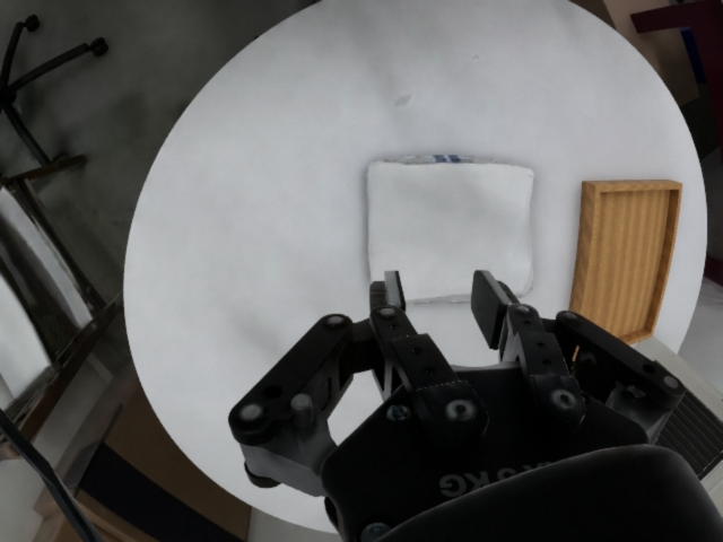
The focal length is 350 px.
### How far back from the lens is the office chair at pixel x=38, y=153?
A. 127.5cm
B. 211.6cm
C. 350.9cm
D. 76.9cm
D

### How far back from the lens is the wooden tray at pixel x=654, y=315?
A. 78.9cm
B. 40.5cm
B

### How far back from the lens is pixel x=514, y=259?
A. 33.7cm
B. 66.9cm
A

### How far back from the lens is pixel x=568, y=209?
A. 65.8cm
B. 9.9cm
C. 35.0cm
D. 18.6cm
C

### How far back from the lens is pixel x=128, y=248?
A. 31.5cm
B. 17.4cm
A

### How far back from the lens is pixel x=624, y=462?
3.3cm.

